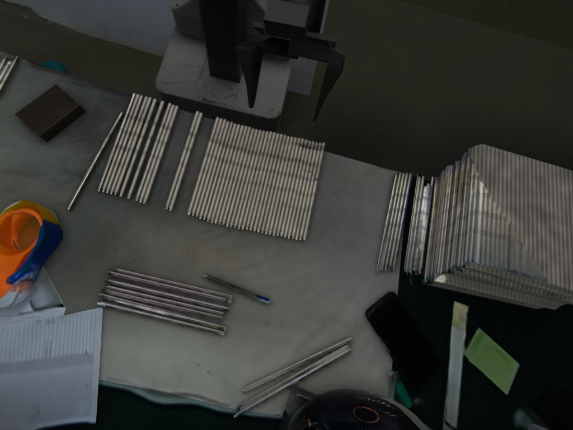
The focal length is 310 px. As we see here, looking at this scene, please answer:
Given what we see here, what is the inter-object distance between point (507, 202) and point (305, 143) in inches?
15.99

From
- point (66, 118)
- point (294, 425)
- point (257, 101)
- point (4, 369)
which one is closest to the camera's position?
point (294, 425)

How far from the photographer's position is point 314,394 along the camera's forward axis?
1.876 ft

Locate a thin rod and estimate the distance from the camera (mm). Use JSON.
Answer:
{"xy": [295, 205], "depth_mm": 652}

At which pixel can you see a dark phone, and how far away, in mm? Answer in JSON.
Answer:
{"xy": [390, 308], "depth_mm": 623}

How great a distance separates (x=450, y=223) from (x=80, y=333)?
0.715 m

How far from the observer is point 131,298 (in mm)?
570

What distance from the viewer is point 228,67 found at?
116.6 cm

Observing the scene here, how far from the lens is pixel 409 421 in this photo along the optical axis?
0.460 m

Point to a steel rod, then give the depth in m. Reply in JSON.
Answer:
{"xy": [87, 174], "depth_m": 0.613}

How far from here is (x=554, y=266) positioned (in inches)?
21.49

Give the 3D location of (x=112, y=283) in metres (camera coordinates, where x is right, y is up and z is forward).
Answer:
(-0.321, -0.125, 0.572)

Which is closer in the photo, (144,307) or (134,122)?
(144,307)

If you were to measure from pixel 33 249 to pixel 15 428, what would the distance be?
28.7 centimetres

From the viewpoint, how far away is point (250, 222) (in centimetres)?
63.4

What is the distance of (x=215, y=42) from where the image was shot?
1.060 meters

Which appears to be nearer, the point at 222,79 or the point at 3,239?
the point at 3,239

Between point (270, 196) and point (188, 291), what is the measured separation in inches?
9.67

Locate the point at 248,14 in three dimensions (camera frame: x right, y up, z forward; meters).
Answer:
(-0.137, 0.730, 1.129)

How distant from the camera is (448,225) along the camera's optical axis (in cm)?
61.3
